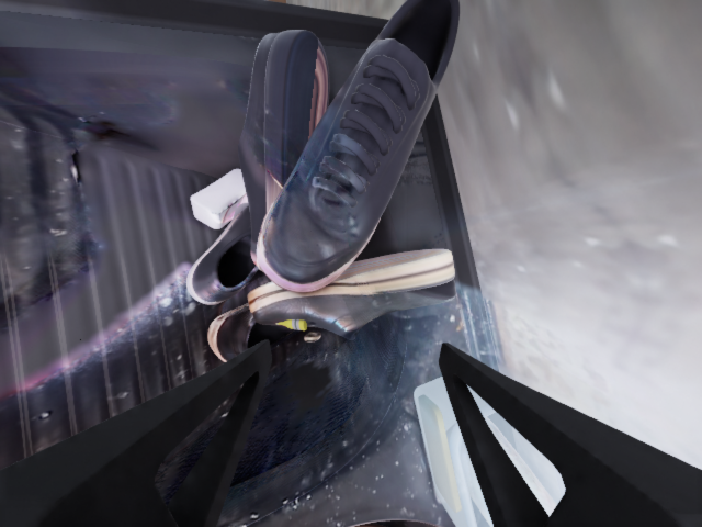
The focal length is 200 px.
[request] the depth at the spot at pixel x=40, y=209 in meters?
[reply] Approximately 0.196m.
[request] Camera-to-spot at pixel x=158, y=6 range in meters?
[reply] Approximately 0.193m.
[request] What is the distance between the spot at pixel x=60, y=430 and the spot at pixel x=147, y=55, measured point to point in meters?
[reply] Approximately 0.357m.
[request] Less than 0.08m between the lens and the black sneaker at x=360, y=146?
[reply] no
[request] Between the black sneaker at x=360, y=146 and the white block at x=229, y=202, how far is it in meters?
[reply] Estimated: 0.233m.
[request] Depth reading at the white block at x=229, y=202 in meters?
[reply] 0.292m.
